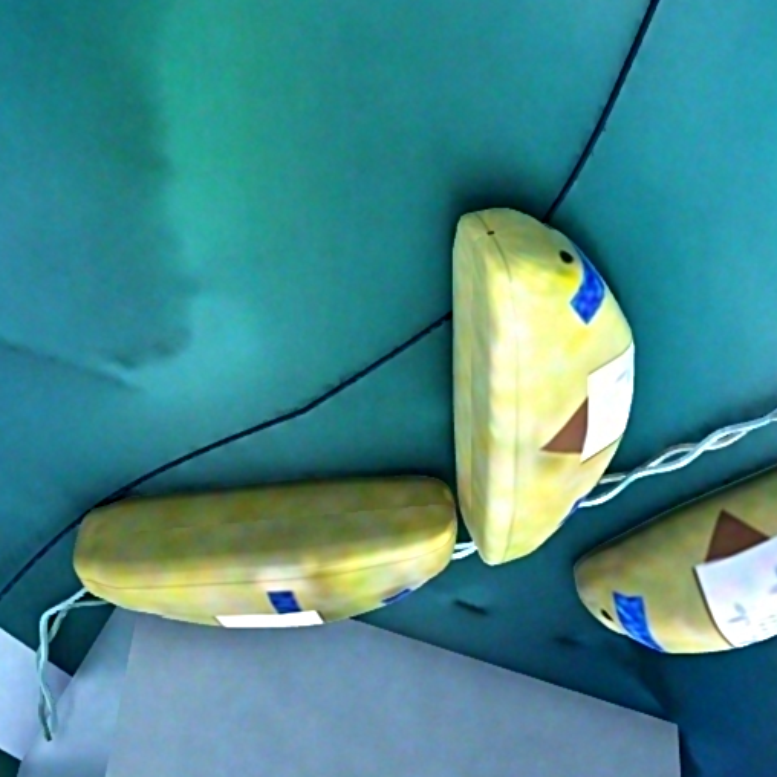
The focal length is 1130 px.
**how long is the thing, the yellow rounded block at pixel (210, 537)**
approximately 9.0 centimetres

**Would a 8 centimetres slot accommodate the yellow rounded block at pixel (210, 537) widthwise? Reply YES or NO.**
YES

